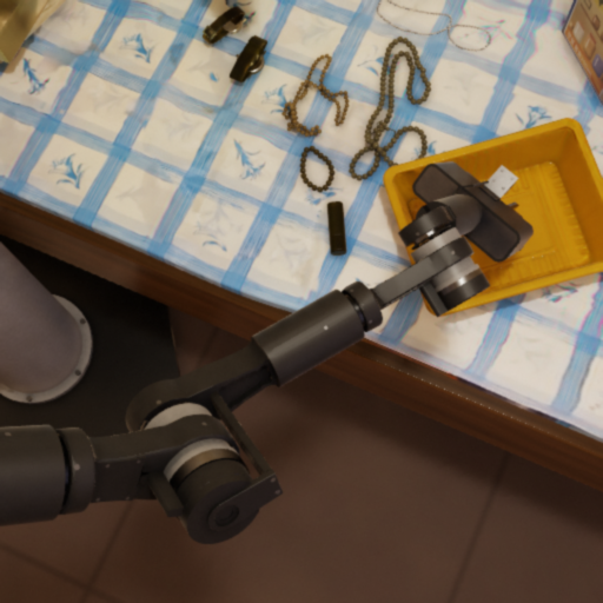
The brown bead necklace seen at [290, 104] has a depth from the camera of 1.35 meters.
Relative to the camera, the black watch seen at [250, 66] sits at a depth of 1.39 meters.
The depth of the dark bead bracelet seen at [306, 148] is 1.35 meters.
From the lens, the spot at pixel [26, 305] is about 1.47 meters away.
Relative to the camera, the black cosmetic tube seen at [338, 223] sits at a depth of 1.29 meters.
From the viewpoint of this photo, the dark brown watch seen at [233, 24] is 1.41 meters away.
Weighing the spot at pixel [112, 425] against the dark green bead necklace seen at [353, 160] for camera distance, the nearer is the dark green bead necklace seen at [353, 160].
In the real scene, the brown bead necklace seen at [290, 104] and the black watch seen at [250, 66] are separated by 0.10 meters, point to point.
